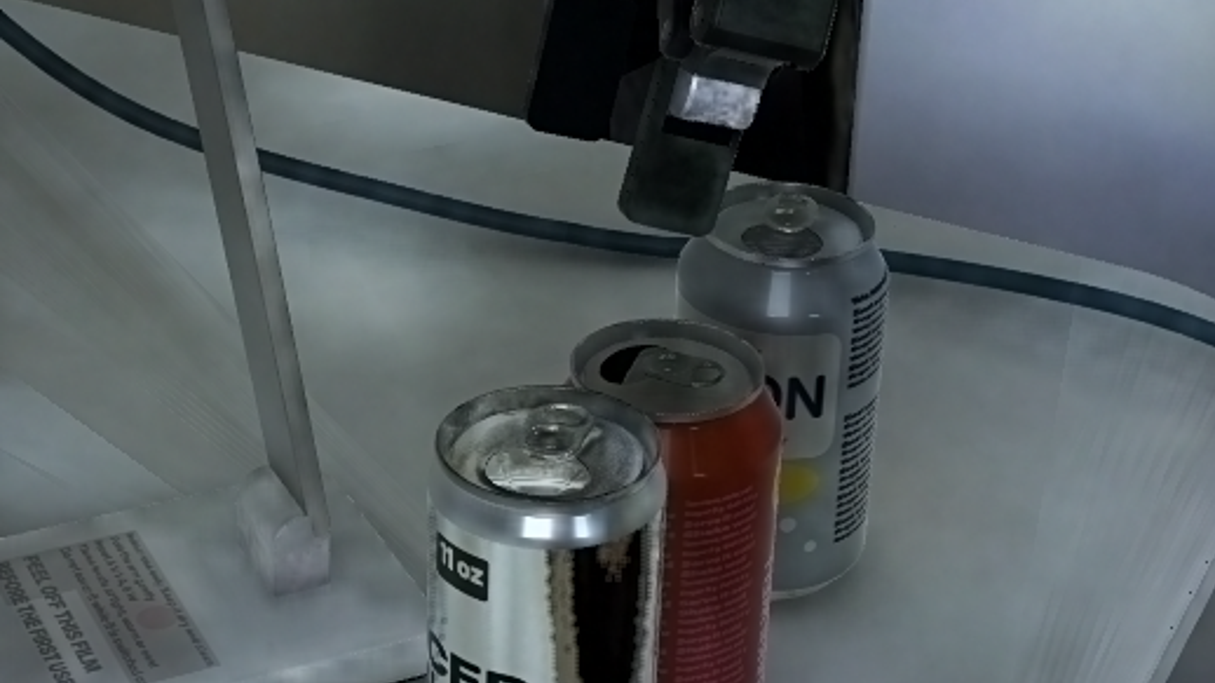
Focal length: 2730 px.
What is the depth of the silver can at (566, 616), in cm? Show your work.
Actual size ≈ 5.6 cm
Edges: (427, 615), (658, 617)
Size in pixels = √((658 - 427)² + (617 - 615)²) = 231 px
Distance = focal length · actual size / size in pixels = 2730 · 5.6 / 231 = 66.2 cm
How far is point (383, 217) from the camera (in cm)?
109.3
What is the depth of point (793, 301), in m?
0.815
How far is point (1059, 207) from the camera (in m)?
1.736
